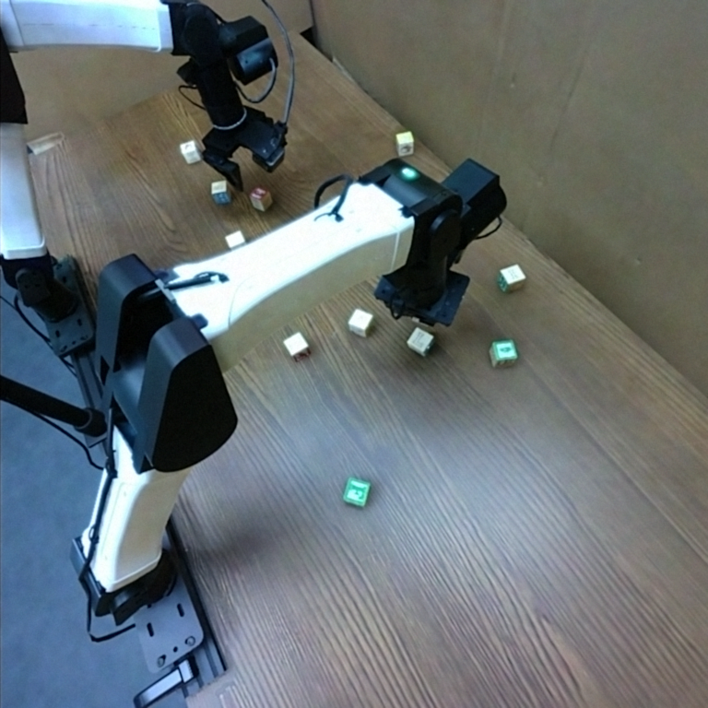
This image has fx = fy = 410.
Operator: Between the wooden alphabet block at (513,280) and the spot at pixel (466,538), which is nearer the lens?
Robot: spot at pixel (466,538)
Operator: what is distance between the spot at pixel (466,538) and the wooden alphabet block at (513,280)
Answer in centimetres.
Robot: 40.3
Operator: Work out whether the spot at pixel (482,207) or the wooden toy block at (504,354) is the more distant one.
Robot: wooden toy block at (504,354)
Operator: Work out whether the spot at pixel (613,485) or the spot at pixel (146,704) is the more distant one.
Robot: spot at pixel (613,485)
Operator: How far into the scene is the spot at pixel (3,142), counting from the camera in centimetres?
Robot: 50.4
